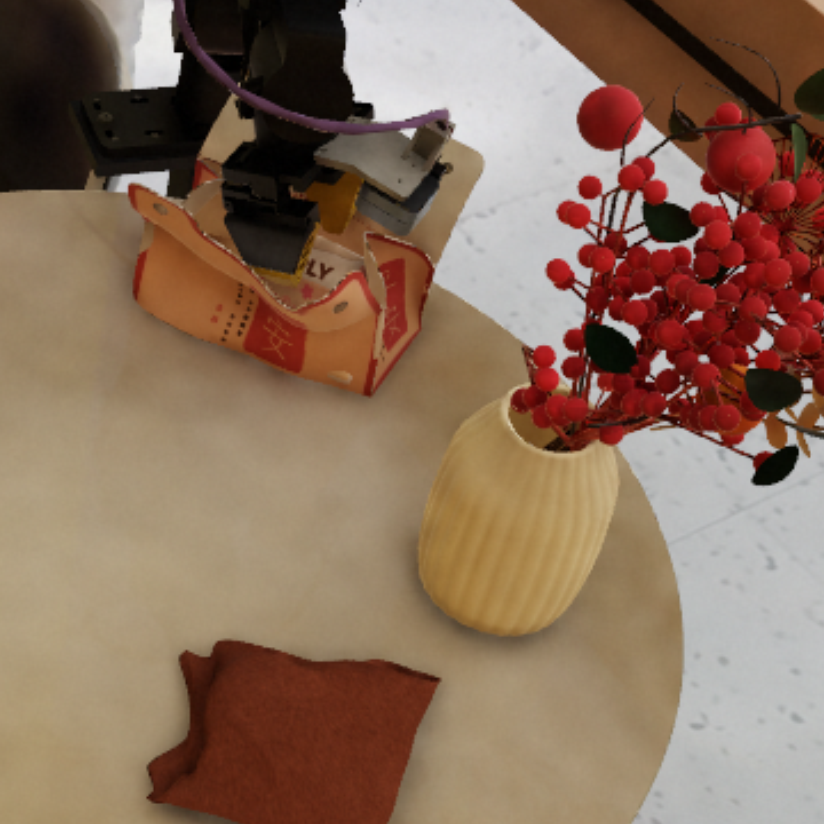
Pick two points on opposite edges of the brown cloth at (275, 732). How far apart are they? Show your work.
True size ≈ 13.2 cm
Opposite edges: (189, 711), (407, 766)
Apparent size = √((407 - 189)² + (766 - 711)²) = 225 px
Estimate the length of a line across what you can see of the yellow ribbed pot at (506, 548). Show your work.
True size ≈ 11.0 cm
Opposite edges: (435, 476), (599, 549)
Apparent size = √((599 - 435)² + (549 - 476)²) = 180 px
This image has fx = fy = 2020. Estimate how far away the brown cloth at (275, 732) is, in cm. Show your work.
Depth = focal length × true size / apparent size = 2020 × 13.2 / 225 = 118.5 cm
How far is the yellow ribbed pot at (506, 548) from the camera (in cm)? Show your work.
Depth = focal length × true size / apparent size = 2020 × 11.0 / 180 = 123.4 cm
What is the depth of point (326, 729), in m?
1.173
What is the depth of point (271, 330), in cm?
140.4
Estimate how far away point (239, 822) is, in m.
1.150
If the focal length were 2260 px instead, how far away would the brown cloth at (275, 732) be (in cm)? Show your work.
Depth = focal length × true size / apparent size = 2260 × 13.2 / 225 = 132.6 cm
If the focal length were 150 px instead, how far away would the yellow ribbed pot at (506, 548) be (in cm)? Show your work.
Depth = focal length × true size / apparent size = 150 × 11.0 / 180 = 9.2 cm
